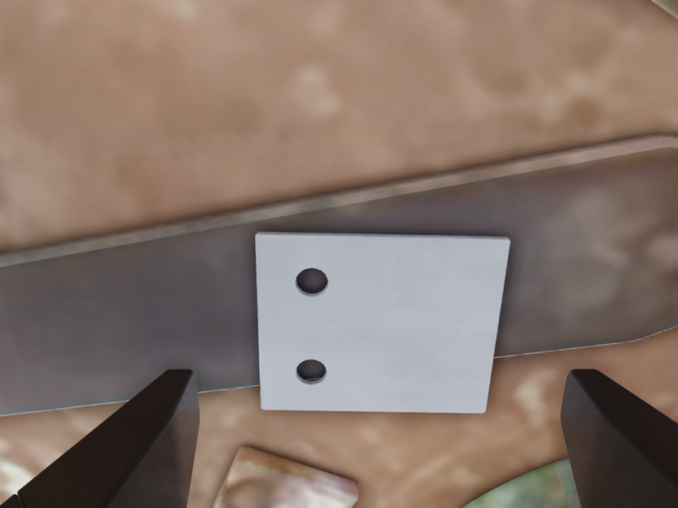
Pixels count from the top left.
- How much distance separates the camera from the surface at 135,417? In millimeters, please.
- ~94 mm
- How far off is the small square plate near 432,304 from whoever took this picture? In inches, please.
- ~4.9 in
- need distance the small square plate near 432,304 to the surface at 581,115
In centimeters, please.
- ~4.0 cm
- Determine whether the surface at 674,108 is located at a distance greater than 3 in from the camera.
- yes
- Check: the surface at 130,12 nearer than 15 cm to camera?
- yes
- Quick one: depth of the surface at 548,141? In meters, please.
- ~0.119 m
